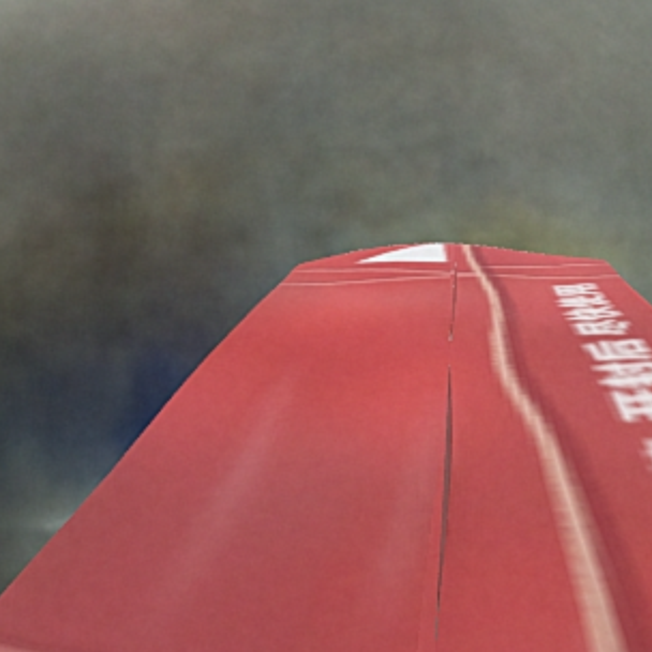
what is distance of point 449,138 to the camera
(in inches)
It's about 12.5 in away.
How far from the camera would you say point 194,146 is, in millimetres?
Looks like 266 mm.
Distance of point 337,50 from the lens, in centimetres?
The depth is 27.7 cm.
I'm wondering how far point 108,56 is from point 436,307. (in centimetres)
Estimated: 22.9 cm.
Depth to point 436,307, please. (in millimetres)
82 mm from the camera.
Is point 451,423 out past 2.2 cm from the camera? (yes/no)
yes
